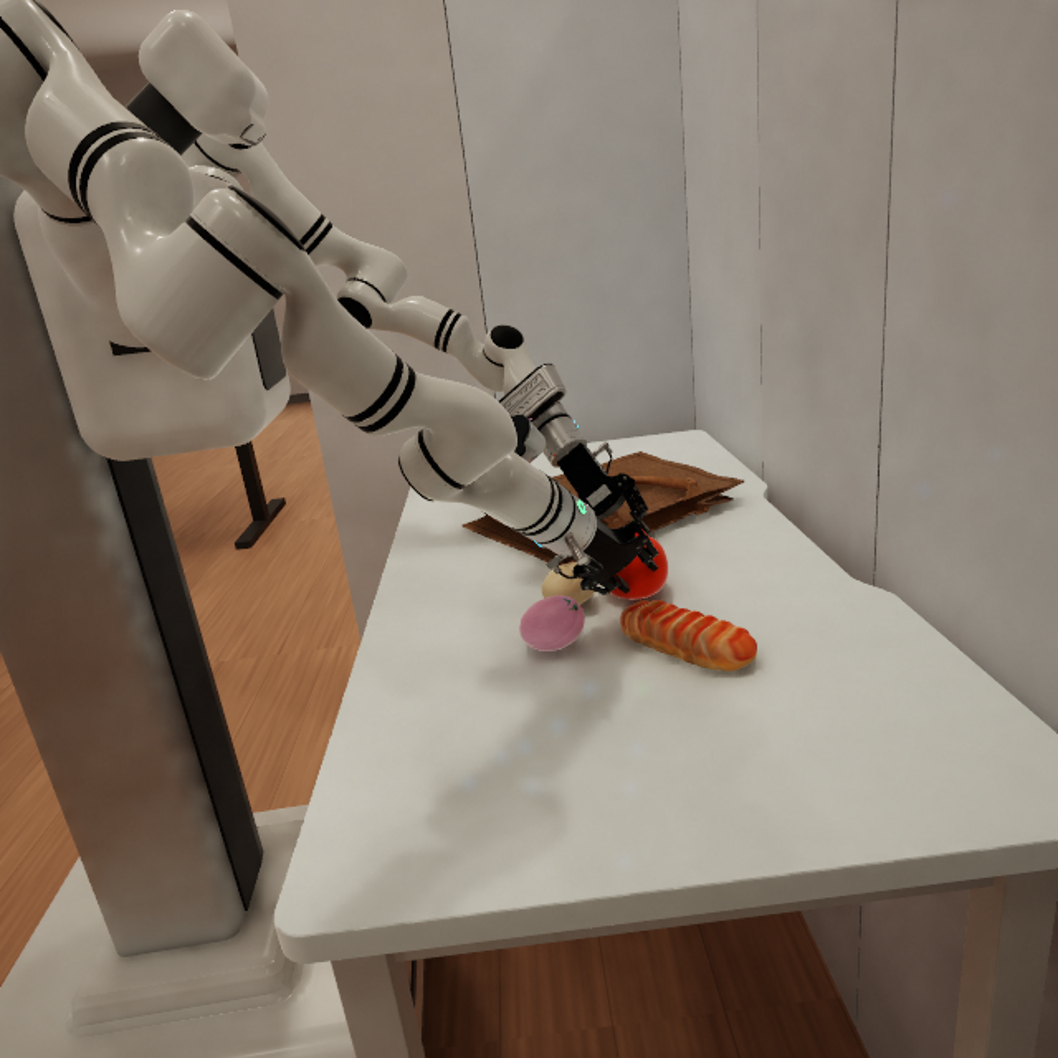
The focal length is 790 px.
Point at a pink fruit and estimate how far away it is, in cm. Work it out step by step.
Location: (548, 614)
Endpoints: (529, 646), (575, 600)
Size in the image = sqrt((575 - 529)^2 + (646 - 600)^2) = 65 px
Real size: about 6.6 cm
Distance from the camera = focal length * real size / size in the image = 790 * 6.6 / 65 = 80.2 cm
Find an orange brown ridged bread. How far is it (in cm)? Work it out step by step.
Location: (711, 640)
Endpoints: (621, 613), (755, 657)
Size in the image = sqrt((755 - 621)^2 + (657 - 613)^2) = 141 px
Real size: about 14.8 cm
Distance from the camera = focal length * real size / size in the image = 790 * 14.8 / 141 = 82.9 cm
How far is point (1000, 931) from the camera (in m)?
0.572
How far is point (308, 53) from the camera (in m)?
1.439
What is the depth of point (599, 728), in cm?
69.5
